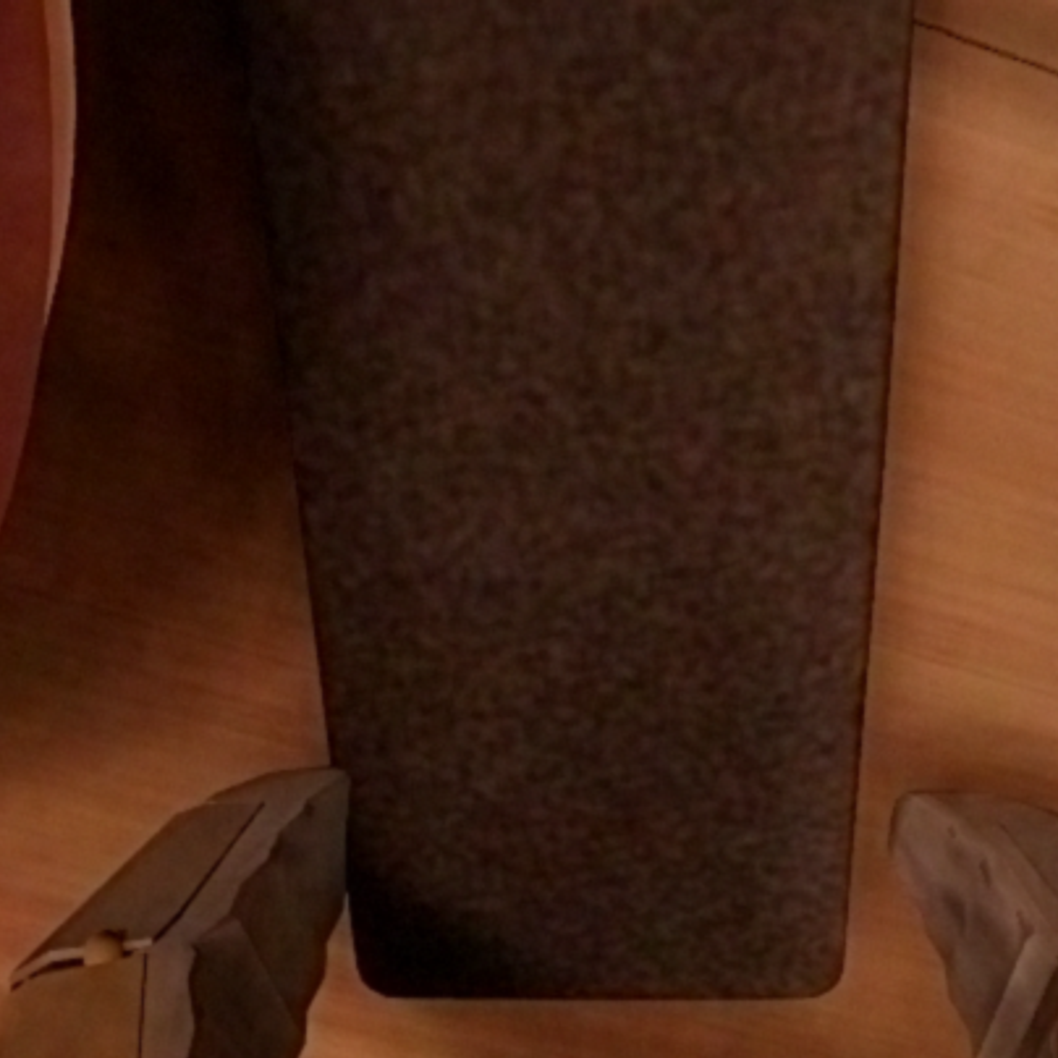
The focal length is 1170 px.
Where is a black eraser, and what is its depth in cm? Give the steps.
Location: (540, 498)
Endpoints: (299, 500), (881, 500)
Apparent size = 881 - 299 = 582 px
Real size ≈ 5.0 cm
Depth = focal length · real size / apparent size = 1170 · 5.0 / 582 = 10.1 cm
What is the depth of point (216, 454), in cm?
12.9
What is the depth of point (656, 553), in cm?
10.3
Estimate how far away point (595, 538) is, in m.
0.103
